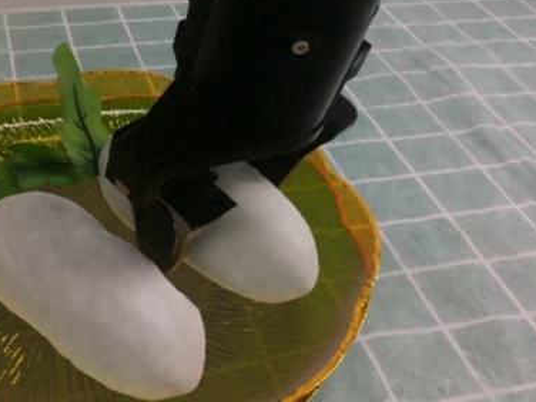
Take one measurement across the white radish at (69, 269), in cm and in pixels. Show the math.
True span ≈ 5.1 cm
Edge pixels: (26, 320), (104, 228)
Span in pixels = √((104 - 26)² + (320 - 228)²) = 121 px
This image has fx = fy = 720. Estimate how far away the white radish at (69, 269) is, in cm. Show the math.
Distance = focal length × true span / span in pixels = 720 × 5.1 / 121 = 30.3 cm
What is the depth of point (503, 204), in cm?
44.1
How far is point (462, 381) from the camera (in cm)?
33.6
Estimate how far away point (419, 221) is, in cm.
42.4
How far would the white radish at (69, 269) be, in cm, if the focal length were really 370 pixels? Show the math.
Distance = focal length × true span / span in pixels = 370 × 5.1 / 121 = 15.6 cm
